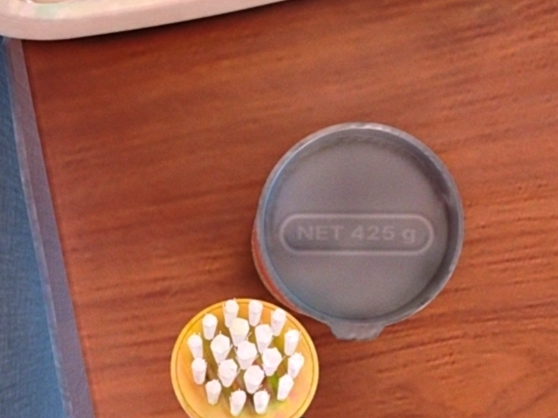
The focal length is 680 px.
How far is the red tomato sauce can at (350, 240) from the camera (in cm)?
21.5
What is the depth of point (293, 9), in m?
0.294
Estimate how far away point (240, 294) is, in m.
0.295
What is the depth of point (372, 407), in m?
0.295
